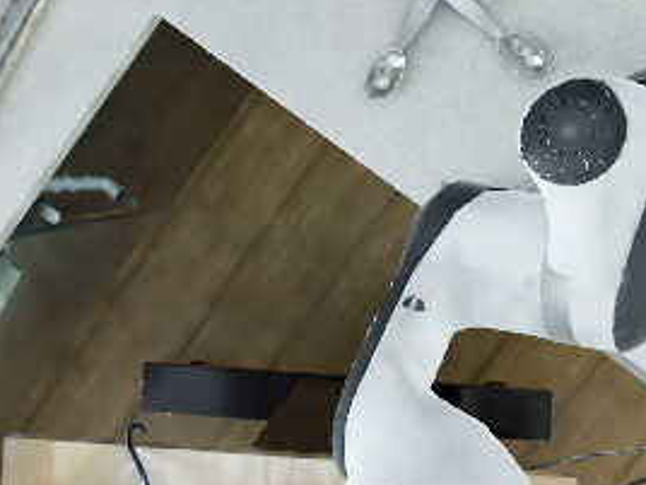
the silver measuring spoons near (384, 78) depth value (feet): 3.9
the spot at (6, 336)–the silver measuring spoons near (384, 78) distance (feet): 2.1
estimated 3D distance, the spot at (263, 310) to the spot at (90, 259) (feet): 1.5
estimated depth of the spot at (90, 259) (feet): 5.7
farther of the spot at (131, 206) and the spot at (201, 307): spot at (201, 307)
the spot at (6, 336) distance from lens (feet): 5.2
